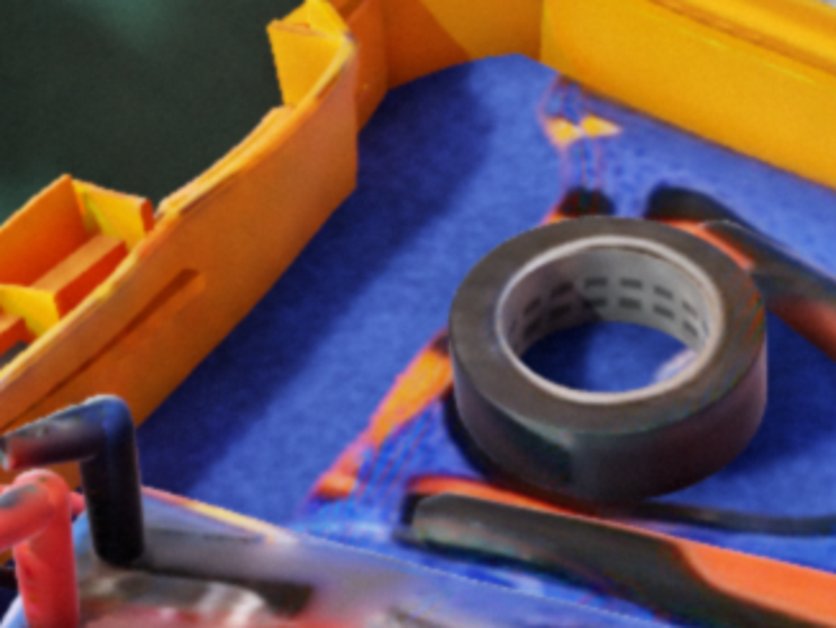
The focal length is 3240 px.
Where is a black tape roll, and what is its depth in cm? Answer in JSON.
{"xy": [668, 452], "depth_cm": 54.6}
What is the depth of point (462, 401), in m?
0.557
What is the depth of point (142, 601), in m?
0.479
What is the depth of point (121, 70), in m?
0.738
